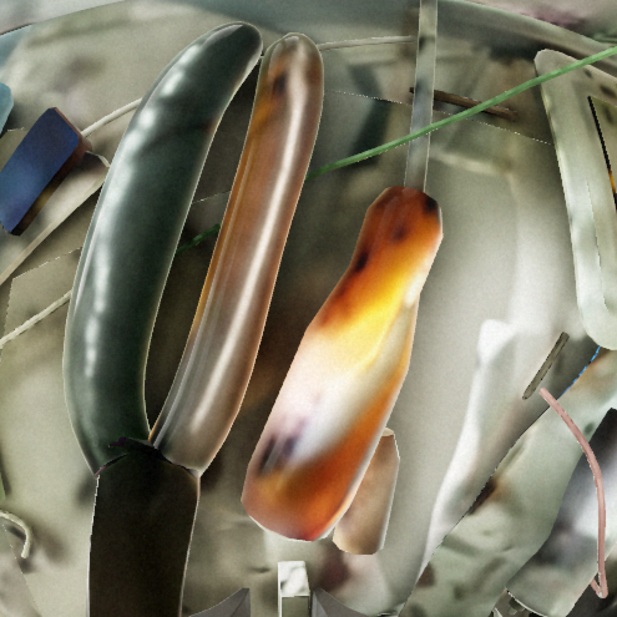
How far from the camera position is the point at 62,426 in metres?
0.118

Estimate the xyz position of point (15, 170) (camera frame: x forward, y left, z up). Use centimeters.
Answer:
(10.5, 9.6, 4.7)

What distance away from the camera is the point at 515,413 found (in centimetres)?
13.6

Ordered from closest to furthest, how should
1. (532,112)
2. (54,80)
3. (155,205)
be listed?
(155,205), (54,80), (532,112)

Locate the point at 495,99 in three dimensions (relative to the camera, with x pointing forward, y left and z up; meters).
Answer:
(0.103, -0.057, 0.063)

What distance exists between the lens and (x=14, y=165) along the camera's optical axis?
0.344 feet

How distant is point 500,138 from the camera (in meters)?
0.130

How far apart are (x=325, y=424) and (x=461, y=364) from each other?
2.37 inches

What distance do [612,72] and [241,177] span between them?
0.636 feet

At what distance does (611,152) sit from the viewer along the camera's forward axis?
0.351ft

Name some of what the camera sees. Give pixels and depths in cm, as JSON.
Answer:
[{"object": "pale rectangular cover", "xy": [601, 119], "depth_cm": 10.9}, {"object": "orange handled screwdriver", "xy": [394, 264], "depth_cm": 10.4}, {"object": "small silvery-grey block", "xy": [299, 603], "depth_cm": 10.9}, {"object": "large pliers", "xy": [130, 252], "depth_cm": 9.4}, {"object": "crumpled grey-green strip", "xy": [496, 519], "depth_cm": 11.7}]

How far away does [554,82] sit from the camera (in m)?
0.111

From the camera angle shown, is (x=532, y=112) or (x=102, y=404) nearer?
(x=102, y=404)

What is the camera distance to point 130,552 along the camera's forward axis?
9.7cm

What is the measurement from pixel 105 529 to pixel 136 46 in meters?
0.161

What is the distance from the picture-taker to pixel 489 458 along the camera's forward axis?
136 mm

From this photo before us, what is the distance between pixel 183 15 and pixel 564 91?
5.48 inches
